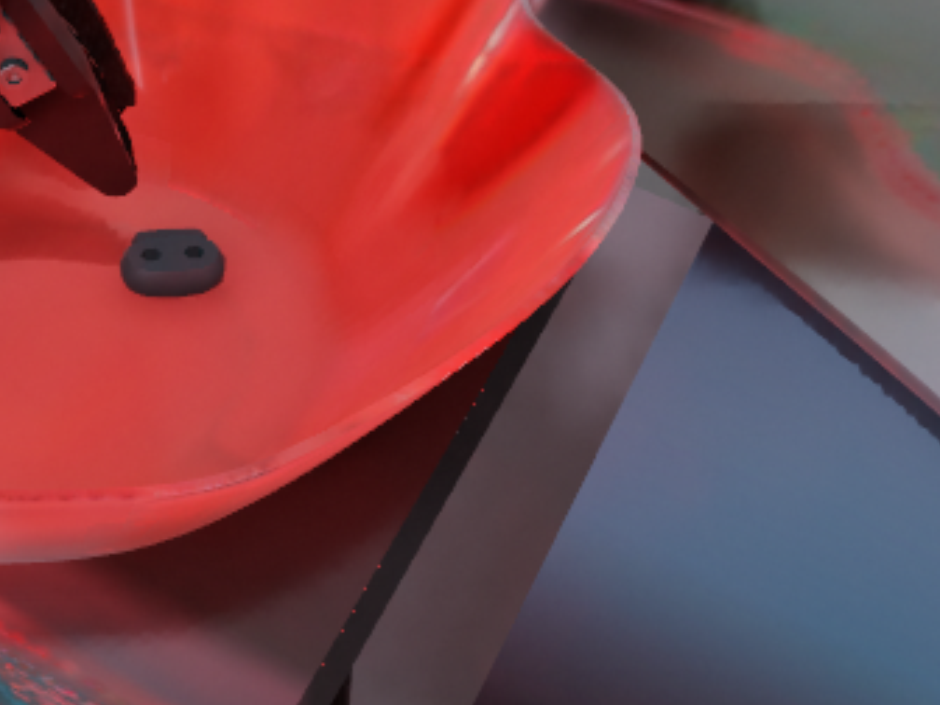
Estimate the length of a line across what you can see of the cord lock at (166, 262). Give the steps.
True size ~ 2.2 cm
Edge pixels: (120, 262), (226, 262)
Size in the image = 226 - 120 = 106 px
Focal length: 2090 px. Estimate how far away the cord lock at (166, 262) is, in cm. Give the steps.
Distance from the camera = focal length * true size / size in the image = 2090 * 2.2 / 106 = 43.4 cm
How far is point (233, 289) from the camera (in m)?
0.45
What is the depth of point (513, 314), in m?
0.35
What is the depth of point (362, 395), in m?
0.41
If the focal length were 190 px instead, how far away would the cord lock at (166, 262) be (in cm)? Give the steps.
Distance from the camera = focal length * true size / size in the image = 190 * 2.2 / 106 = 3.9 cm
